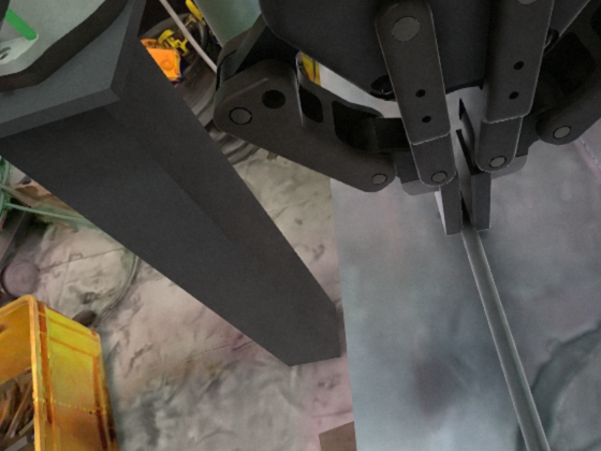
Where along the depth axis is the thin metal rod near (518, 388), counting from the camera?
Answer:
Roughly 134 mm.
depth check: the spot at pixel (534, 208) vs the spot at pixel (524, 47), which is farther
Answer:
The spot at pixel (534, 208).
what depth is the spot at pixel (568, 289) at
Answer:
Roughly 164 mm.
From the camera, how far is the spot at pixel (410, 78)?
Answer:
Roughly 102 mm.
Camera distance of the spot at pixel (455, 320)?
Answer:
Roughly 174 mm.
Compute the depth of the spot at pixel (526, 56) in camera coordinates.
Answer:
Roughly 98 mm.
